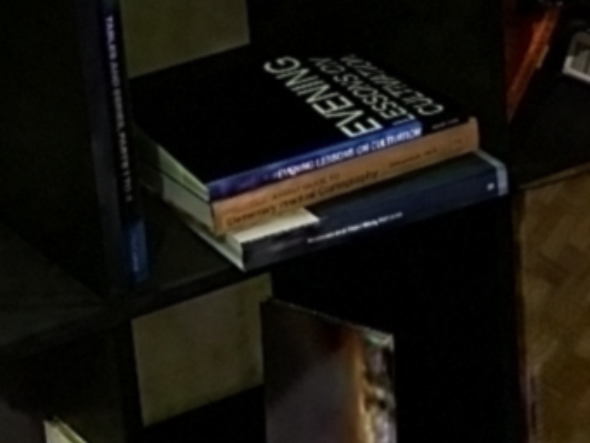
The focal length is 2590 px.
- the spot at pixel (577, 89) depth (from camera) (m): 2.23
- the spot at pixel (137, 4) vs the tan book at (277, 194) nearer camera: tan book at (277, 194)
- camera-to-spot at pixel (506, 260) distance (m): 2.12
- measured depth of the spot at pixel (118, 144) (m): 1.91
